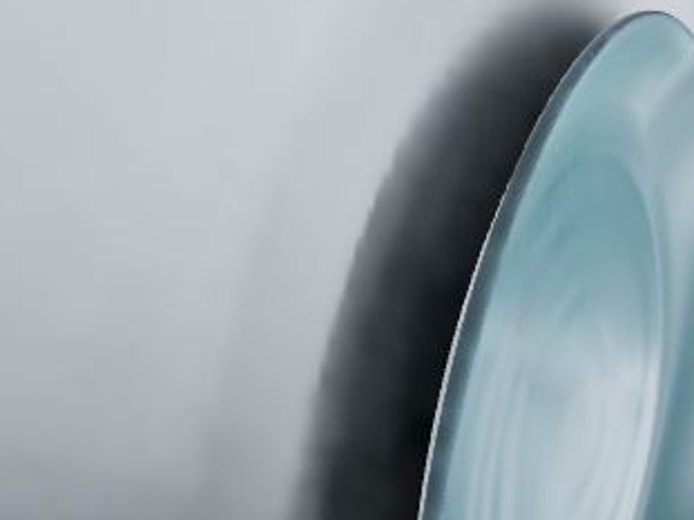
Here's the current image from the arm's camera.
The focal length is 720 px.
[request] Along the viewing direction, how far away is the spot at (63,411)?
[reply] 70 millimetres
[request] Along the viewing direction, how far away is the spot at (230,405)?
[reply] 86 millimetres
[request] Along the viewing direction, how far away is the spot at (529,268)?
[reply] 130 millimetres
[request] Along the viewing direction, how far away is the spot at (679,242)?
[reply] 203 millimetres
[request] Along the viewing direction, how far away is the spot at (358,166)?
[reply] 98 millimetres
